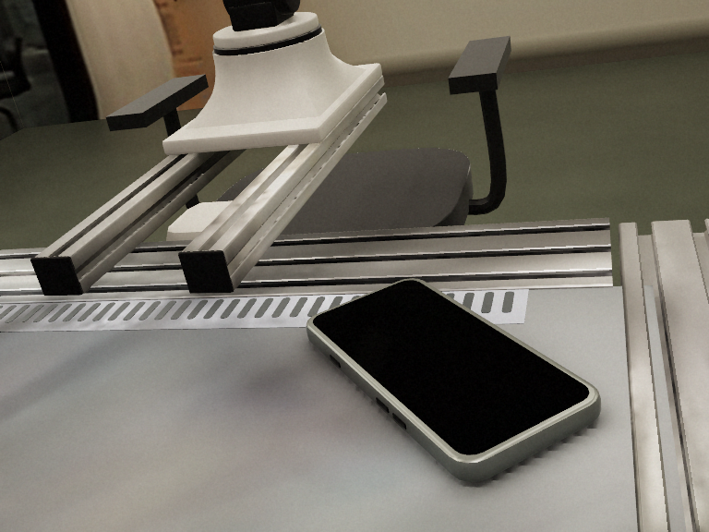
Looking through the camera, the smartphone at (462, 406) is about 34.1 cm away.
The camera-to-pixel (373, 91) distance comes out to 79.5 cm.
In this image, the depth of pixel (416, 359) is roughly 37.9 cm.
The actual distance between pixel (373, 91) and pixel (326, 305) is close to 38.3 cm.
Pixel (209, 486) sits 34.0 cm from the camera.
